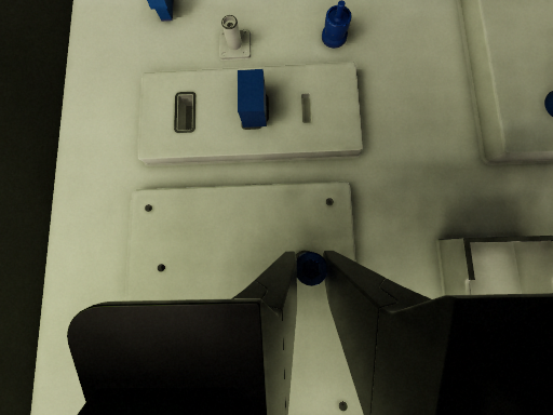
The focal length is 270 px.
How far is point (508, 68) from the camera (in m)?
0.133
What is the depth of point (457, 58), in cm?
15.0
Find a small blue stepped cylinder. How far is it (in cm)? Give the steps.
Pixel: (333, 27)
Endpoints: (325, 21), (348, 26)
Size in the image = sqrt((348 - 325)^2 + (26 - 21)^2) = 24 px
True size ≈ 1.3 cm
Distance from the camera = focal length * true size / size in the image = 270 * 1.3 / 24 = 14.6 cm
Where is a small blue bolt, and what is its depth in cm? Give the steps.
Pixel: (317, 269)
Endpoints: (310, 252), (312, 286)
Size in the image = sqrt((312 - 310)^2 + (286 - 252)^2) = 34 px
True size ≈ 1.3 cm
Distance from the camera = focal length * true size / size in the image = 270 * 1.3 / 34 = 10.3 cm
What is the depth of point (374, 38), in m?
0.154
